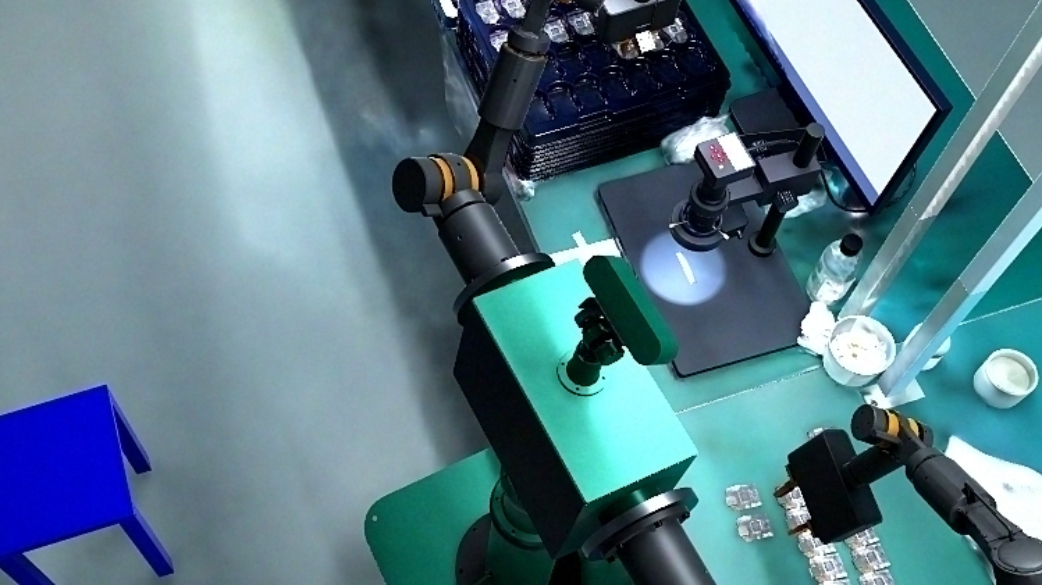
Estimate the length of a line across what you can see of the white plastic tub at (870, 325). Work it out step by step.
Real span ≈ 11.9 cm
Opposite edges: (851, 386), (869, 318)
Span in the image = √((869 - 851)² + (386 - 318)²) = 70 px
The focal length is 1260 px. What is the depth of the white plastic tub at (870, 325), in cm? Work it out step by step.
Depth = focal length × real span / span in the image = 1260 × 11.9 / 70 = 214.2 cm
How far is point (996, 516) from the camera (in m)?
1.460
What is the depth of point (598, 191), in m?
2.371
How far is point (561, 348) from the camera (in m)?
1.707
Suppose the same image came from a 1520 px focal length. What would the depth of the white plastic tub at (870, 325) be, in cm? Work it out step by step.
Depth = focal length × real span / span in the image = 1520 × 11.9 / 70 = 258.4 cm
